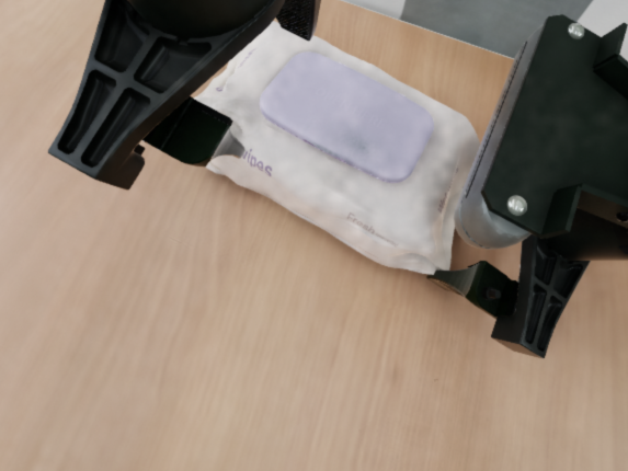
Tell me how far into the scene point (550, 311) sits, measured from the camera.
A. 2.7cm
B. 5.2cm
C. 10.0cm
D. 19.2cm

D

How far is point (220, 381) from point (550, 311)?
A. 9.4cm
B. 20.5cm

B

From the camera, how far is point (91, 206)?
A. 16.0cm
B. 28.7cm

B

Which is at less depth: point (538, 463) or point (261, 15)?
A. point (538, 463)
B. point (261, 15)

B

